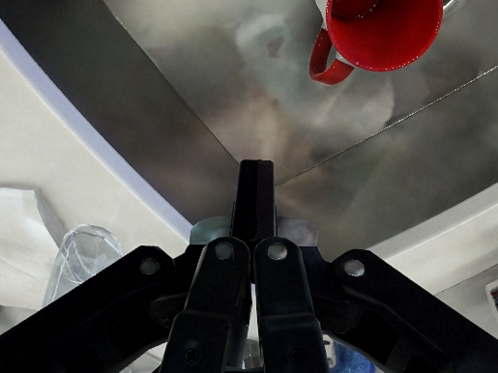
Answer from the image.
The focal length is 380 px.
Q: The white napkin located at (6, 232) relative to the end effector axis, up/down, as seen from the wrist camera? Round it.
A: Down 12 cm
Q: How far must I translate sideways so my jaws align with the white napkin located at (6, 232)? Round it.
A: Left 21 cm
Q: Along the direction of approach, how far does the white napkin located at (6, 232) lie ahead of the tips? Round it.
A: 7 cm
